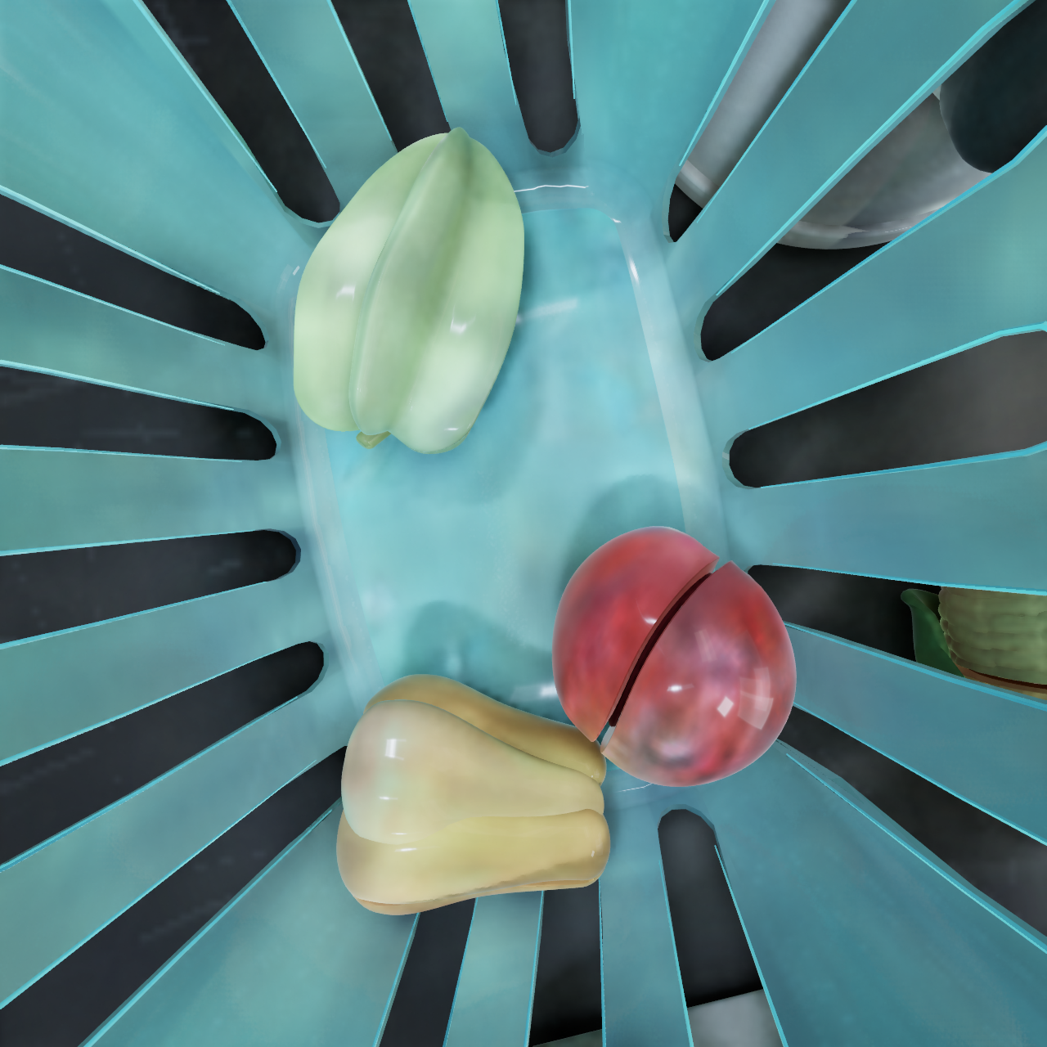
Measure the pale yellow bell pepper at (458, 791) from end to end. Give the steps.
Physical size ≈ 5.5 cm
Endpoints: (341, 798), (601, 784)
Size in pixels = √((601 − 341)² + (798 − 784)²) = 260 px
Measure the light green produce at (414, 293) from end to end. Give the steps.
Physical size ≈ 7.3 cm
Endpoints: (348, 430), (486, 148)
Size in pixels = √((486 − 348)² + (430 − 148)²) = 314 px
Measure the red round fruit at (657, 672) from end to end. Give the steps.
Physical size ≈ 4.7 cm
Endpoints: (590, 740), (752, 578)
Size in pixels = √((752 − 590)² + (740 − 578)²) = 229 px
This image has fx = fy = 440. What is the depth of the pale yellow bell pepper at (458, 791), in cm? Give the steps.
Distance = focal length × physical size / size in pixels = 440 × 5.5 / 260 = 9.3 cm
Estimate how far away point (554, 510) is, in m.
0.13
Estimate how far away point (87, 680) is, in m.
0.08
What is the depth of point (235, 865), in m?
0.15
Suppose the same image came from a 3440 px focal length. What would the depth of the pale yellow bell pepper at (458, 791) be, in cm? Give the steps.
Distance = focal length × physical size / size in pixels = 3440 × 5.5 / 260 = 72.8 cm
